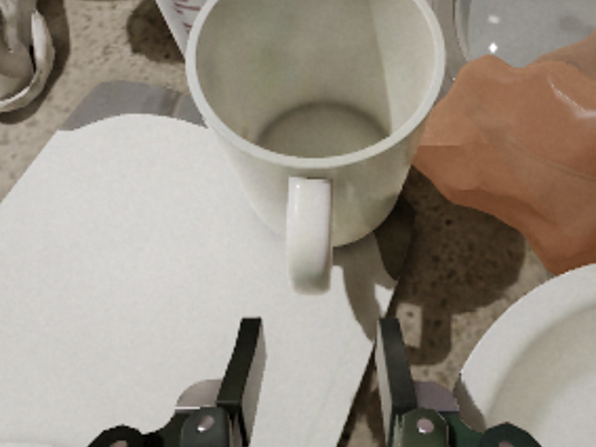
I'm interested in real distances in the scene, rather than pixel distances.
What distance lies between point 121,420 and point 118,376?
0.02 metres

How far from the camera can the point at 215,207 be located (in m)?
0.23

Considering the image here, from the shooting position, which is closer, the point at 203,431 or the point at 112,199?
the point at 203,431

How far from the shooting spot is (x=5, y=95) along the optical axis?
0.895 feet

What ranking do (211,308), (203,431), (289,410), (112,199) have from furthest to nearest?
1. (112,199)
2. (211,308)
3. (289,410)
4. (203,431)

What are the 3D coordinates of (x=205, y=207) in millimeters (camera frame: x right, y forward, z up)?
(-53, 233, 8)

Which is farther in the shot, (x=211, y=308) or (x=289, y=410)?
(x=211, y=308)

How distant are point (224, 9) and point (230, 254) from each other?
0.398ft

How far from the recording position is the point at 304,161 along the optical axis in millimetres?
125

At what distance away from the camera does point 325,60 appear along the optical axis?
203mm

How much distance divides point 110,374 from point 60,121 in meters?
0.17

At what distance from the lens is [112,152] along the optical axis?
0.25m

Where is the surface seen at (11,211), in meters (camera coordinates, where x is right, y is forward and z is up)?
(-0.168, 0.245, 0.005)

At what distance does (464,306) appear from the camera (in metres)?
0.21

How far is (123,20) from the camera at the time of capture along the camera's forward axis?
0.30 metres

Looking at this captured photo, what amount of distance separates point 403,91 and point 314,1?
0.182 ft

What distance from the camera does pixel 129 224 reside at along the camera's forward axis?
0.23 m

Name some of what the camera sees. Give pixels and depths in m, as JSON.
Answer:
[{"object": "white cup", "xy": [340, 121], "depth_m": 0.231}]
